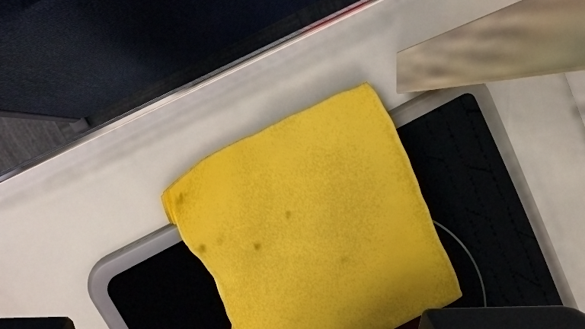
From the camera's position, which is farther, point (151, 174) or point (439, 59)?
point (151, 174)

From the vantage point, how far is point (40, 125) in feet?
2.667

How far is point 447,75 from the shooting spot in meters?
0.144

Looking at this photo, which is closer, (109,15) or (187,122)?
(187,122)

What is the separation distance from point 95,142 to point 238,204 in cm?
6.4

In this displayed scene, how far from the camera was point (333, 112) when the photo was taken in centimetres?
17.9

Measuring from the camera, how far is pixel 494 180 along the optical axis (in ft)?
0.651

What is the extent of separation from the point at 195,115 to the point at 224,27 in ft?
1.819

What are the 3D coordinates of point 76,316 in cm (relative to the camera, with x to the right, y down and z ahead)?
(-9.3, 6.5, 18.7)

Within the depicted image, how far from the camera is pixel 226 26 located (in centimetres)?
69.4

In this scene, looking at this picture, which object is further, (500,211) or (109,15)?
(109,15)

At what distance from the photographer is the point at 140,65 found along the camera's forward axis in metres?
0.669

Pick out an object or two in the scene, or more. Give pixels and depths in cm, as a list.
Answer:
- yellow cloth (318, 241): 18.4 cm

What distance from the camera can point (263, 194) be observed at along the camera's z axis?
0.180 meters

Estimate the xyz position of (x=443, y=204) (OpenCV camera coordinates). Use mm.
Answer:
(68, 18, 197)

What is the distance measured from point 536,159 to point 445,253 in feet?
0.210

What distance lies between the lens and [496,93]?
19.8 centimetres

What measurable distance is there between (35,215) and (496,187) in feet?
0.657
